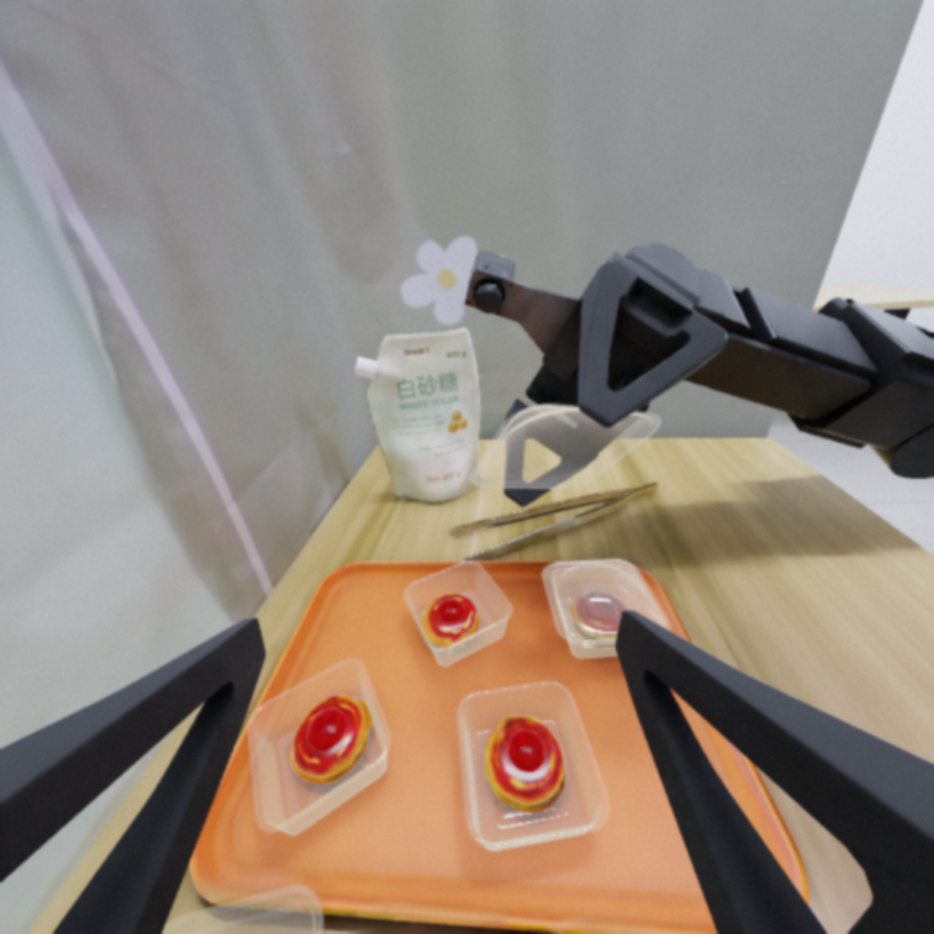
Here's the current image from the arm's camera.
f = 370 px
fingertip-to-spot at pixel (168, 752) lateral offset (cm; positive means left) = +17.7
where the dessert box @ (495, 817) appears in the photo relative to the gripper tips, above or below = below
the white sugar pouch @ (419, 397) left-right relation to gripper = left
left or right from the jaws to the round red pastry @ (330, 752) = left
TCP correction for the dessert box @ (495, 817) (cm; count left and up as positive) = (-2.3, -16.1)
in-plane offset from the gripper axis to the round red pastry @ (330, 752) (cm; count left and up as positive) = (+6.7, -14.4)
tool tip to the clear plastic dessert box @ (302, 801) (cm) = 19.2
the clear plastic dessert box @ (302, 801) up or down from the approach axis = down
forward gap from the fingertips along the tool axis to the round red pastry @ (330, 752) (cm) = 6.0
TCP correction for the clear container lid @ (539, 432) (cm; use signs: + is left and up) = (-5.0, +2.6)
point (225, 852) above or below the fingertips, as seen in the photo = below
